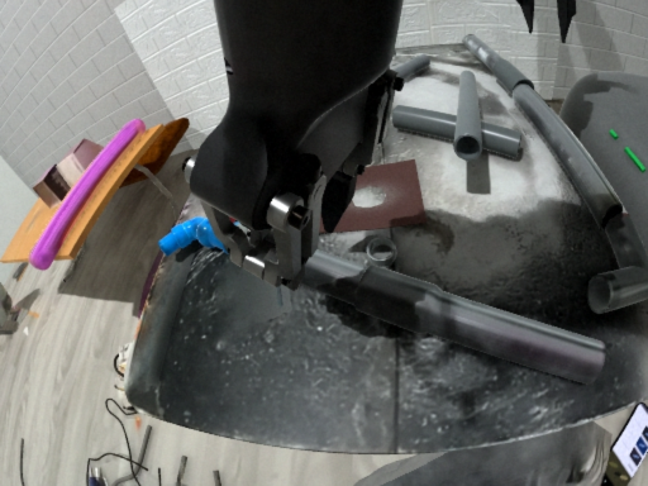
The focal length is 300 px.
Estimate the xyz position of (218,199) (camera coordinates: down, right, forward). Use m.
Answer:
(-0.012, -0.028, 0.076)

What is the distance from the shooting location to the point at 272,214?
0.244 feet

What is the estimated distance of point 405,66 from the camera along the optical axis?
36.9 cm

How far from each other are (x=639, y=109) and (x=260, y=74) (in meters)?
0.536

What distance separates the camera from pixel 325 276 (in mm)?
191

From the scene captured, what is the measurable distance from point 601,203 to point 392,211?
0.180 meters

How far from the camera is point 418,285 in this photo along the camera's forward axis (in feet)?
0.551

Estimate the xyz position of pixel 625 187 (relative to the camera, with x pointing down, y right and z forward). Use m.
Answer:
(-0.069, 0.378, 0.240)

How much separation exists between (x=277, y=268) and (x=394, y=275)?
9.3 centimetres

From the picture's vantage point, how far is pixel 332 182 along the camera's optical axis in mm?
162

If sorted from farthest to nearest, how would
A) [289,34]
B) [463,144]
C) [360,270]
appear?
[463,144] > [360,270] > [289,34]

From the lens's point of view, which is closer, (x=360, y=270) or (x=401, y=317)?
(x=401, y=317)

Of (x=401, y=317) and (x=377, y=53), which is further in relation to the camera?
(x=401, y=317)

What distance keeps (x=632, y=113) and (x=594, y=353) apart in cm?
39.8

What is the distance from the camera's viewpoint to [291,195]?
7.6cm

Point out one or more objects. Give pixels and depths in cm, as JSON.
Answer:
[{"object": "orange table", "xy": [146, 141], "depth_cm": 54.3}, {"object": "grey pipe", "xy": [399, 291], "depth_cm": 16.7}]

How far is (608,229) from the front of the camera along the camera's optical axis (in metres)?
0.163

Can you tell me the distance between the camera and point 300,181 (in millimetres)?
81
